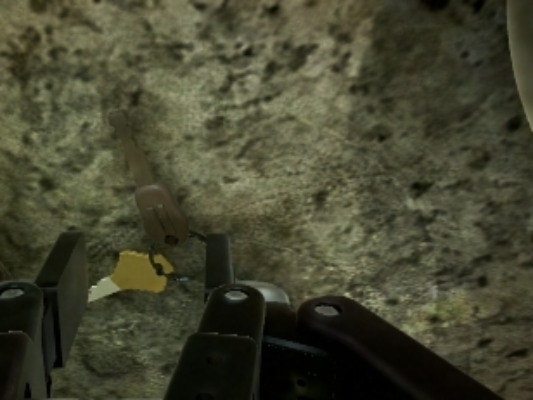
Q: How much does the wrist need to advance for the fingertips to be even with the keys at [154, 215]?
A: approximately 38 mm
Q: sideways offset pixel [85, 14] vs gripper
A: left: 17 mm
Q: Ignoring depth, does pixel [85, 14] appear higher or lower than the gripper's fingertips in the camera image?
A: higher
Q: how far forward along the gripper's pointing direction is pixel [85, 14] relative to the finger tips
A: approximately 21 mm
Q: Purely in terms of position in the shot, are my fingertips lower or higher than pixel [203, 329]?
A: higher
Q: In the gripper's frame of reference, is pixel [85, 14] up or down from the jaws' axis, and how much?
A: up: 68 mm
